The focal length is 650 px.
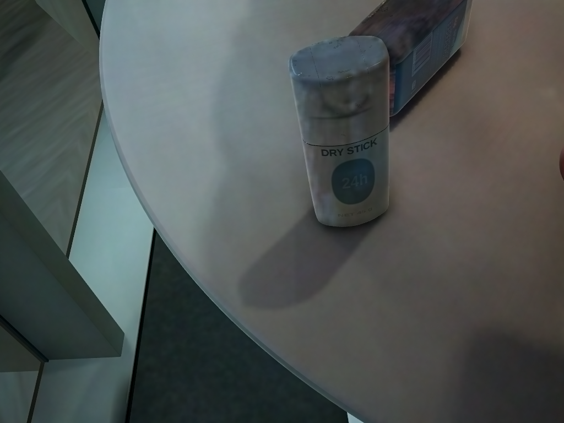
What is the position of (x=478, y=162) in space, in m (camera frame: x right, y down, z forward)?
(0.121, -0.030, 0.398)

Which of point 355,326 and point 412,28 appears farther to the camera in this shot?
point 412,28

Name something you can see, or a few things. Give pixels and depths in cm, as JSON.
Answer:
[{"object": "long white container", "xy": [364, 181], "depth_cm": 35.2}]

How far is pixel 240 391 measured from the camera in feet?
4.680

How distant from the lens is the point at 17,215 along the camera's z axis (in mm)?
1076

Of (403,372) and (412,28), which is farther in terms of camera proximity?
(412,28)

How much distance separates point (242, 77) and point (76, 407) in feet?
3.889

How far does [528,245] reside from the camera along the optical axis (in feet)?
1.184

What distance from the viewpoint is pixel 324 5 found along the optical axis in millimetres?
507

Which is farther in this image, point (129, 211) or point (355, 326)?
point (129, 211)

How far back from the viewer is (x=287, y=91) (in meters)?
0.457

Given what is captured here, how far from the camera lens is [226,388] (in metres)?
1.434

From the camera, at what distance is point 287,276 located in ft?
1.216

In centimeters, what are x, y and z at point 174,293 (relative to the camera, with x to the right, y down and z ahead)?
(-26.4, 20.1, 159.1)

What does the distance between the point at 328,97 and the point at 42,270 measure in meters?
1.001

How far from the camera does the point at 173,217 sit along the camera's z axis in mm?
406

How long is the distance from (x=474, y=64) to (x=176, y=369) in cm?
118.6

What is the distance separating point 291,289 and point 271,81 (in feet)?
0.560
